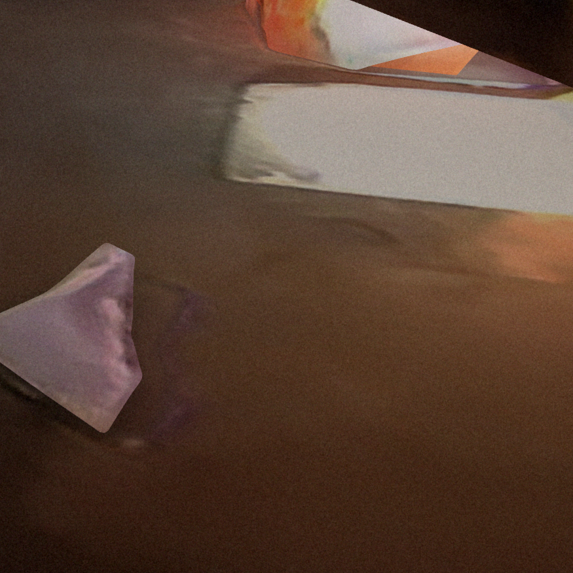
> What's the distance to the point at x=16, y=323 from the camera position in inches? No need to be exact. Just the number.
15
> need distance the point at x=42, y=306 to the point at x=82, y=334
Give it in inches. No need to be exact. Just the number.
1
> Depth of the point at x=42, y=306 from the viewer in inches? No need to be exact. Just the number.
15
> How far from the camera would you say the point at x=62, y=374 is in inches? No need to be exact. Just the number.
14
